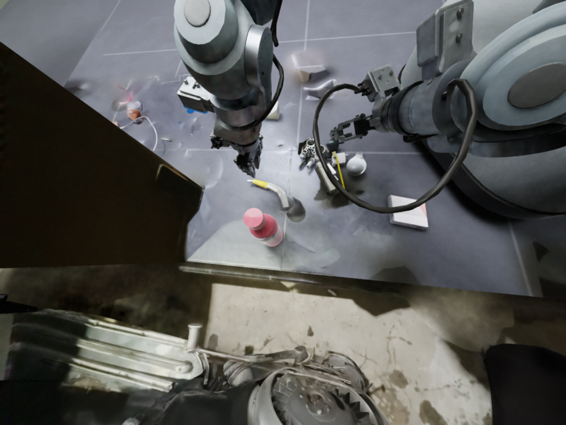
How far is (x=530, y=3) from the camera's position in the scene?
0.33 meters

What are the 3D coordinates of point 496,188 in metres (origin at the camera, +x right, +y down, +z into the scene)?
(0.494, -0.055, 0.387)

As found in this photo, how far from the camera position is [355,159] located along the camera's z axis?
0.51 meters

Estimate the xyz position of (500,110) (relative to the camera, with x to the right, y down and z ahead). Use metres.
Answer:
(0.175, -0.082, 0.135)

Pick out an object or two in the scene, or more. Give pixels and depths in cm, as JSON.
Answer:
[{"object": "glass bulb", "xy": [357, 162], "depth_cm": 49.9}, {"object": "bent grey tube", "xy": [282, 193], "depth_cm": 54.3}]

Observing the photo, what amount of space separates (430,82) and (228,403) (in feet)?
1.75

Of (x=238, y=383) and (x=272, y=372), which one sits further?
(x=272, y=372)

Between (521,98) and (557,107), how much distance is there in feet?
0.07

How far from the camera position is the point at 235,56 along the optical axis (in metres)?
0.18

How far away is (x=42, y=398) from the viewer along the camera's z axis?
0.33 meters

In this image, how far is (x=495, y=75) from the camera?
129mm

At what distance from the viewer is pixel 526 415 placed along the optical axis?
396 mm

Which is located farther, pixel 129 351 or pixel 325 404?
pixel 129 351

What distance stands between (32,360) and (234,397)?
0.50 metres

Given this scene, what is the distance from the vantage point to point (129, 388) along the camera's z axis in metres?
0.34

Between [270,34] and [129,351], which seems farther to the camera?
[129,351]

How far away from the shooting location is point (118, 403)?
1.060 ft

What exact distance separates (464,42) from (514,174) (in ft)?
1.14
